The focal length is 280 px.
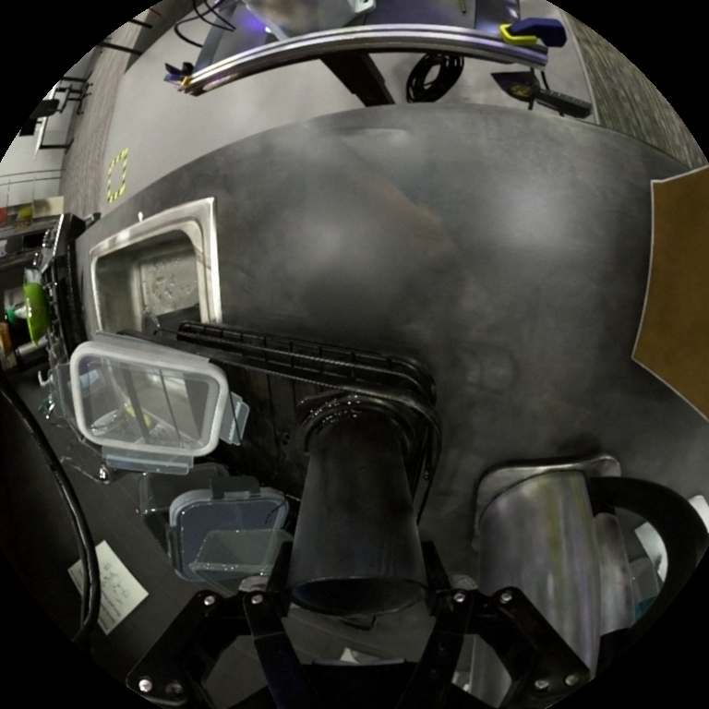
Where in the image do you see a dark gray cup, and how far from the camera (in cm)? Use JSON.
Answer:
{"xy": [356, 435], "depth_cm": 16.0}

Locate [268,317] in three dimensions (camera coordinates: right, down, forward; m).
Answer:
(-0.091, -0.039, 0.281)

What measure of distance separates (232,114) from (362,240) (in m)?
1.645

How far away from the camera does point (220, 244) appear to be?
0.905 feet

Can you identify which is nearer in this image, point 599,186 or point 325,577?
point 325,577

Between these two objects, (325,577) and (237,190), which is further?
(237,190)

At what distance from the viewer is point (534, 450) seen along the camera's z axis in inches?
8.63

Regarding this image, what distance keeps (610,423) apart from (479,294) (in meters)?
0.187

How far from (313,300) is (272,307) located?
50 millimetres

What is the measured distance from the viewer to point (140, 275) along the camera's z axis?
556 mm

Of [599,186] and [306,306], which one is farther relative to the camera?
[306,306]

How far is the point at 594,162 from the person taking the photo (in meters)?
0.122

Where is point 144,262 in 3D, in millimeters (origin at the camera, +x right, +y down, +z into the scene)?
(-529, -231, 534)

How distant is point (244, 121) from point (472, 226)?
5.195ft

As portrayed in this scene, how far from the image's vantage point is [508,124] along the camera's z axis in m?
0.141

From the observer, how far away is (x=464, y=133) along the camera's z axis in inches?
6.21

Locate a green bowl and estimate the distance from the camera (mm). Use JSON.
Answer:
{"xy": [41, 328], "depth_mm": 442}

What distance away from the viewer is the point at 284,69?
85.6 centimetres

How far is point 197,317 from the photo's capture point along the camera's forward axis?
0.461m
